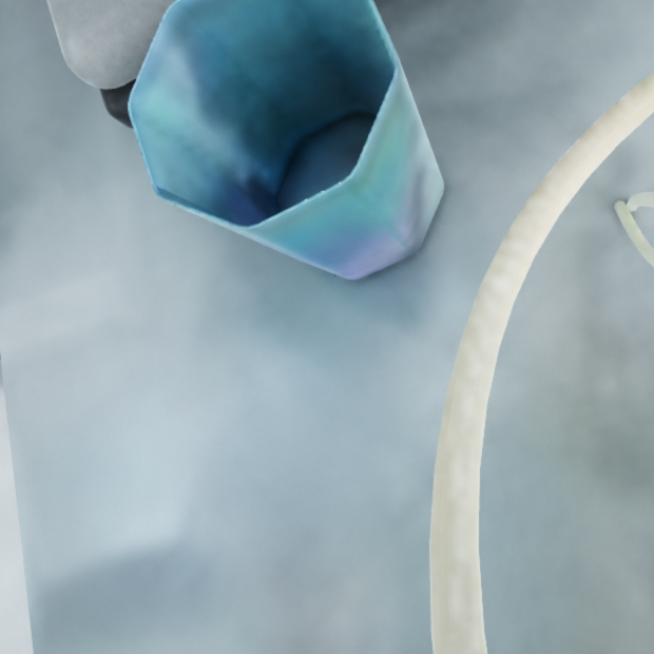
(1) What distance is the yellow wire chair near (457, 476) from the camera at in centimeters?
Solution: 21.3 centimetres
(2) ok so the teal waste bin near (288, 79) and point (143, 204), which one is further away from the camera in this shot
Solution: Point (143, 204)
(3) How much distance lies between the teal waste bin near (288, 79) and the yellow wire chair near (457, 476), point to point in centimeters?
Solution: 65.6 centimetres
